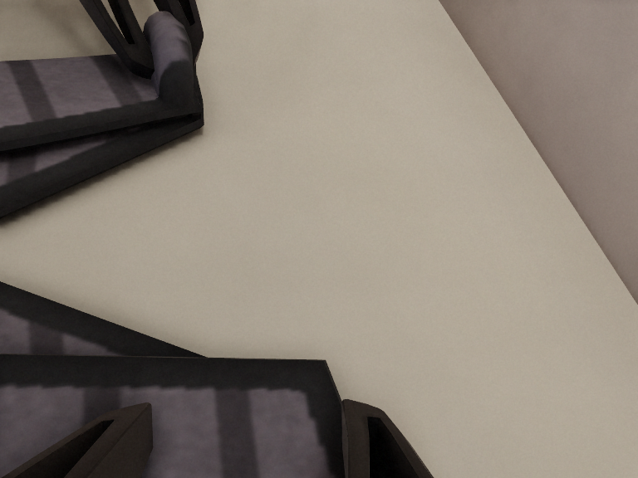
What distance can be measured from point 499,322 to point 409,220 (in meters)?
0.045

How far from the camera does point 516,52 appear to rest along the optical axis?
11.22 inches

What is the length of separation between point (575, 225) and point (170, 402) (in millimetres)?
165

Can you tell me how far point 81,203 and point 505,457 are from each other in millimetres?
133

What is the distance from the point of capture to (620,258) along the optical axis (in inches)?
8.77

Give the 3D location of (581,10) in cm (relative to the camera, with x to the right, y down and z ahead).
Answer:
(10.0, -8.7, 24.5)

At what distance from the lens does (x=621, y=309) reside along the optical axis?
0.207 metres

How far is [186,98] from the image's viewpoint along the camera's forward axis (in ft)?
0.680

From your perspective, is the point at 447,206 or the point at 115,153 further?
the point at 447,206

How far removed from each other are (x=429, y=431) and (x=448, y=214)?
85 mm

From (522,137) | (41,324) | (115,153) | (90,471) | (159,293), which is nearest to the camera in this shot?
(90,471)

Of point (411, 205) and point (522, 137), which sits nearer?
point (411, 205)

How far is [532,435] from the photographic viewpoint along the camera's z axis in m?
0.165

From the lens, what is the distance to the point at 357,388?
6.40 inches

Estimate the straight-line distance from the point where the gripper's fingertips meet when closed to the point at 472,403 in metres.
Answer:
0.070

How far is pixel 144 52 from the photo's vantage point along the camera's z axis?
0.207 m

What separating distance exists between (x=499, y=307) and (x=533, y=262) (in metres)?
0.028

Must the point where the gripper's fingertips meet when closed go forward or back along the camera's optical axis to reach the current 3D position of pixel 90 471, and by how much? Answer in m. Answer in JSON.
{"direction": "back", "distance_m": 0.033}

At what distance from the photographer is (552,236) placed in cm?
22.5

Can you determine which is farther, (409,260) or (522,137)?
(522,137)

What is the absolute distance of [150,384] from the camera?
131mm

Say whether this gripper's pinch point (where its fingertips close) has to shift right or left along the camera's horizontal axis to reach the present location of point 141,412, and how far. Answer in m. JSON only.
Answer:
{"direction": "left", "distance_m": 0.019}

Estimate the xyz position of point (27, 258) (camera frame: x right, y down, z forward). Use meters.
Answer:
(-0.075, 0.005, 0.166)

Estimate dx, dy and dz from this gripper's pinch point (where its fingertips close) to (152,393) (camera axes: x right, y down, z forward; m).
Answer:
(-0.020, -0.006, 0.008)

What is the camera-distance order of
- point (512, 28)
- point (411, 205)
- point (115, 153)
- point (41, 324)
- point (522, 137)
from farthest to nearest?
point (512, 28) → point (522, 137) → point (411, 205) → point (115, 153) → point (41, 324)

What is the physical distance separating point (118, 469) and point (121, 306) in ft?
0.217

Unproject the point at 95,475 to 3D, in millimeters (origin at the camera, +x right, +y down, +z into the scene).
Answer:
(-32, 34, 91)
